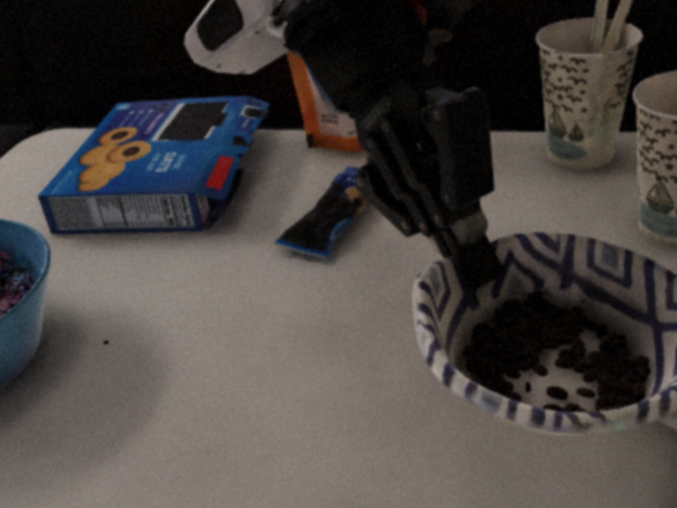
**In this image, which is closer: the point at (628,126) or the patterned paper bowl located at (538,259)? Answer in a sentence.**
It's the patterned paper bowl located at (538,259).

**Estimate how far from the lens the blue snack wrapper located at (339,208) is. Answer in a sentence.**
The blue snack wrapper located at (339,208) sits about 67.5 cm away.

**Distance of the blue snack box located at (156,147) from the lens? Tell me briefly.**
Roughly 75.1 cm.

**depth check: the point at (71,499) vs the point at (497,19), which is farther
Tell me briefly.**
Farther: the point at (497,19)

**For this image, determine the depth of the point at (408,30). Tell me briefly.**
Around 42.3 cm.

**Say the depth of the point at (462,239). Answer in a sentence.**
It's about 42.8 cm away.

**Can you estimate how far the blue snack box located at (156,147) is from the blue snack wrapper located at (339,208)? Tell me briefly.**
About 19.9 cm.

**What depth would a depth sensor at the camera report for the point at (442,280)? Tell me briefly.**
Somewhere near 42.8 cm.

